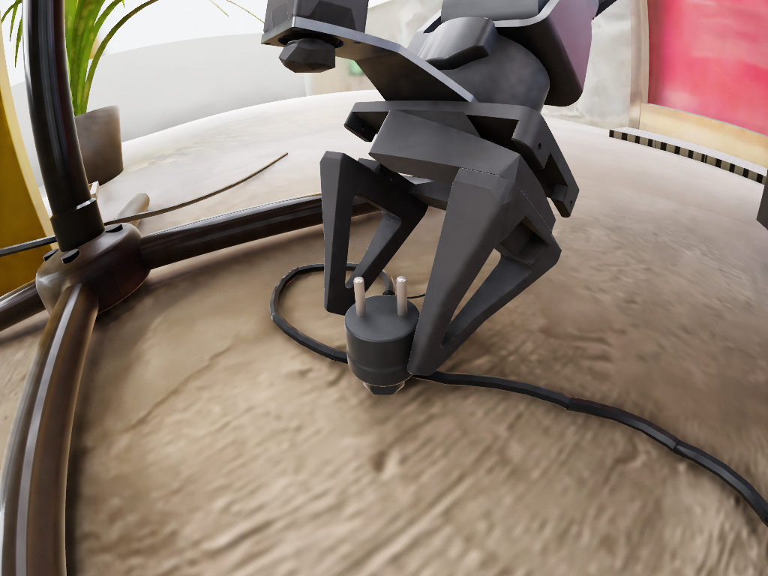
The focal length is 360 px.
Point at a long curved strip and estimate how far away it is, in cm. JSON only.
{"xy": [730, 166], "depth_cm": 57.8}
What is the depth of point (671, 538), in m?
0.075
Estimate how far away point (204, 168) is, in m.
0.765
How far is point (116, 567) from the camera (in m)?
0.078
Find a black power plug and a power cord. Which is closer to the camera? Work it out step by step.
Black power plug: pixel (382, 345), depth ≈ 13.0 cm
Power cord: pixel (697, 455), depth ≈ 9.4 cm
Compare the depths: 9.4 < 13.0
Answer: power cord
